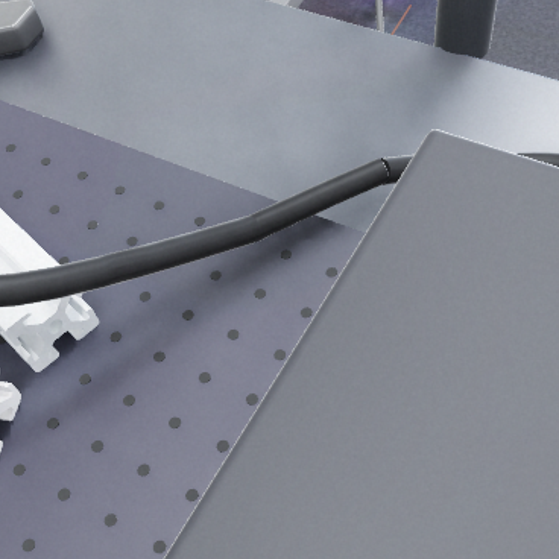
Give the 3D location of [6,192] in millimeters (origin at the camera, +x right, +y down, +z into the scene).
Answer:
(-147, -46, 461)

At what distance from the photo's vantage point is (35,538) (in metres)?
0.344

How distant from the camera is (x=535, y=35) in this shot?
62.05 inches

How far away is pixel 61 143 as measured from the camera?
47.7 cm

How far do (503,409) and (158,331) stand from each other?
18.3 cm

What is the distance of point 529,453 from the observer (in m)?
0.260

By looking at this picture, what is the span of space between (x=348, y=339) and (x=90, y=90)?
0.970 feet

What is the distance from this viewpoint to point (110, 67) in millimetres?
528

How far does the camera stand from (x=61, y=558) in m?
0.337

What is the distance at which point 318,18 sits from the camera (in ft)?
1.737

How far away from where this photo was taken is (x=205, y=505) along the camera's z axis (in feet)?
0.865

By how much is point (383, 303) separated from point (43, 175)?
0.796 feet

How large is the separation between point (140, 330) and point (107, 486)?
7.9 cm

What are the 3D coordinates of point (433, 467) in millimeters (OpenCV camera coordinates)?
(49, 60, 262)

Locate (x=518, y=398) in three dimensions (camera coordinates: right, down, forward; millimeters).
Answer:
(79, 40, 272)

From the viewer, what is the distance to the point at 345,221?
17.22 inches
